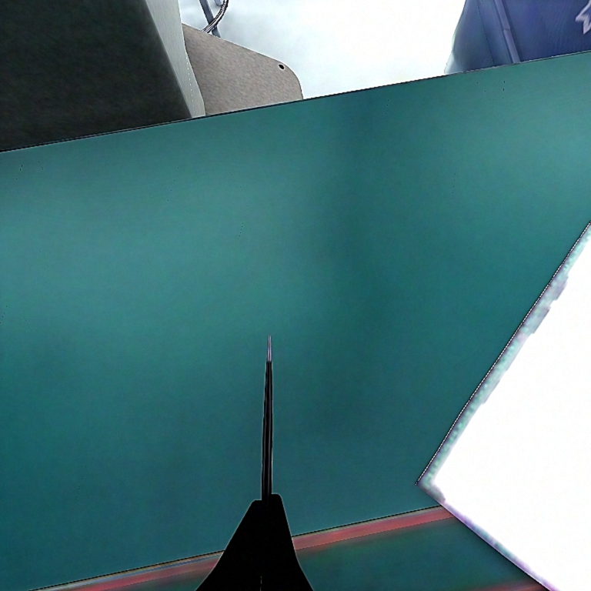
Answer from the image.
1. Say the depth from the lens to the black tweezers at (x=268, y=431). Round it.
12cm.
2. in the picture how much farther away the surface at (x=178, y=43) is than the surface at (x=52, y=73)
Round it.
6cm.
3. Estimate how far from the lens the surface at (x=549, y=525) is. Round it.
17cm.
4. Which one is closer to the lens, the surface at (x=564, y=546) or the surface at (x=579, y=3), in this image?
The surface at (x=564, y=546).
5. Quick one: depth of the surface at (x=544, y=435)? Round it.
18cm.
